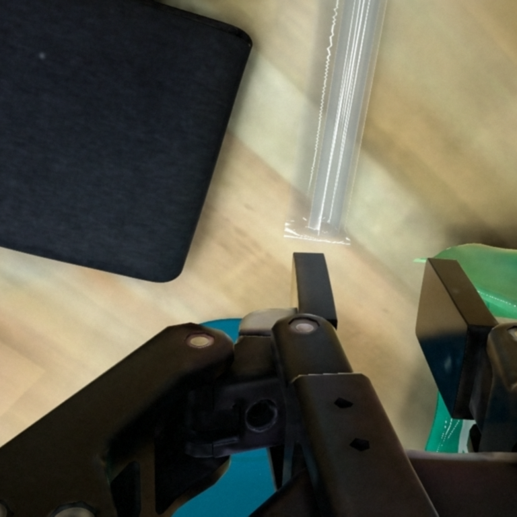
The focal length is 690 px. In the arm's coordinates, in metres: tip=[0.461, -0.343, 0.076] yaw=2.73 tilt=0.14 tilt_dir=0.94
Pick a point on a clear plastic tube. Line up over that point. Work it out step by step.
Clear plastic tube: pixel (345, 31)
Going straight down, the gripper lands at: (348, 178)
Gap right in the picture ≈ -0.007 m
Gap up in the picture ≈ 0.048 m
Picture right, in the arm's axes = (cos(yaw), sin(yaw)) = (cos(2.73), sin(2.73)) = (-0.916, 0.400)
Picture up, in the arm's axes = (-sin(yaw), cos(yaw)) = (-0.400, -0.916)
Move = gap right · picture right + gap up · picture up = -0.007 · (-0.916, 0.400) + 0.048 · (-0.400, -0.916) = (-0.013, -0.047) m
Goal = tip + move = (0.461, -0.343) + (-0.013, -0.047) = (0.448, -0.390) m
Distance to move = √((-0.013)² + (-0.047)²) = 0.049 m
Lined up to begin with (within 0.02 m)? 0.049 ≥ 0.02, so no
